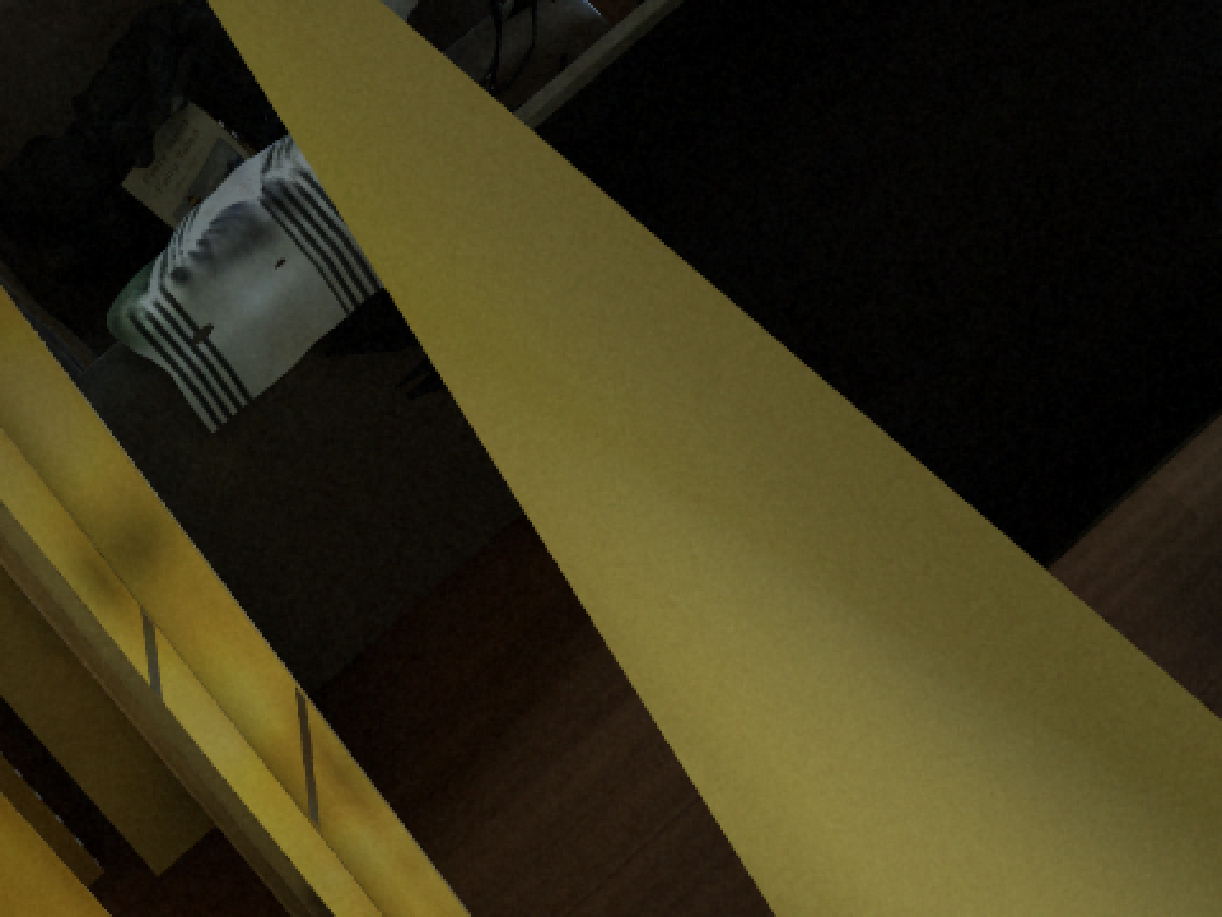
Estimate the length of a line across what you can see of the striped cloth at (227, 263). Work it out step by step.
Actual size: about 19.4 cm
Edge pixels: (185, 216), (305, 352)
Size in pixels = sqrt((305 - 185)^2 + (352 - 216)^2) = 181 px
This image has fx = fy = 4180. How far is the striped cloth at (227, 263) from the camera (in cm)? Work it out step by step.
Depth = focal length * actual size / size in pixels = 4180 * 19.4 / 181 = 448.0 cm
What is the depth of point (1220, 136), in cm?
340.7
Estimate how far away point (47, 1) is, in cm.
515.4
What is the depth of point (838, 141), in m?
3.114
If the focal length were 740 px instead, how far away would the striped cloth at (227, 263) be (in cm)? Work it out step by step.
Depth = focal length * actual size / size in pixels = 740 * 19.4 / 181 = 79.3 cm
